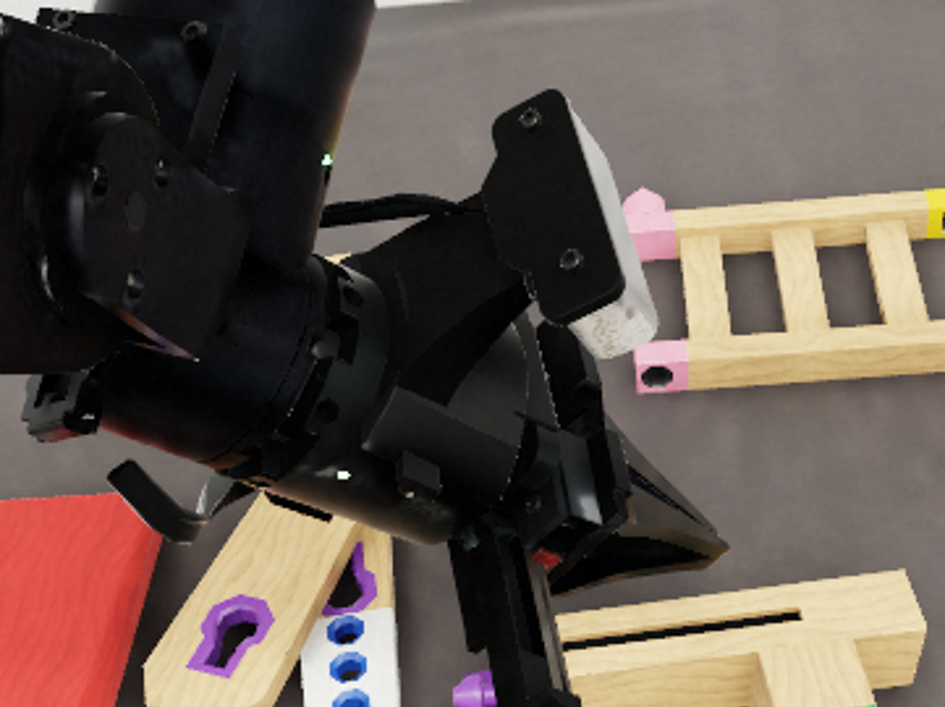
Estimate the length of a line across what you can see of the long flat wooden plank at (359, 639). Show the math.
True size ≈ 3.1 cm
Opposite edges: (306, 643), (395, 638)
Apparent size = √((395 - 306)² + (643 - 638)²) = 89 px
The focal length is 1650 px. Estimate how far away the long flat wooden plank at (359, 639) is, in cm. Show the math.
Distance = focal length × true size / apparent size = 1650 × 3.1 / 89 = 57.5 cm
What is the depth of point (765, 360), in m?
0.628
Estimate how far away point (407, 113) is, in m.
0.790
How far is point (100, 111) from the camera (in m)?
0.291
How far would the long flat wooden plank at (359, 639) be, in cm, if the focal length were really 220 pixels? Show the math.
Distance = focal length × true size / apparent size = 220 × 3.1 / 89 = 7.7 cm
